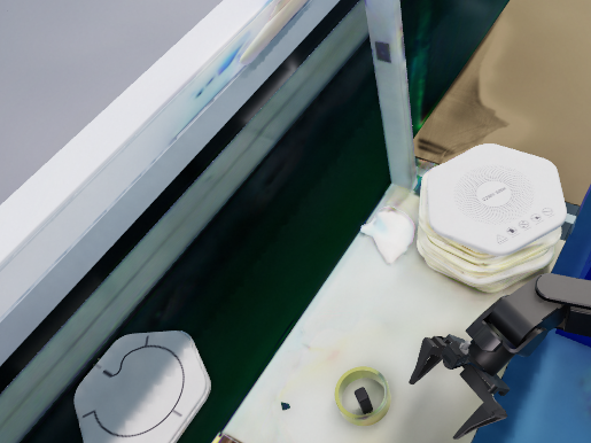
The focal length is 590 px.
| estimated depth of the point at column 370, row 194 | 128 cm |
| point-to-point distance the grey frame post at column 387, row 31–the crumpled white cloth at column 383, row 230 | 39 cm |
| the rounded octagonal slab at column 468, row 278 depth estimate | 104 cm |
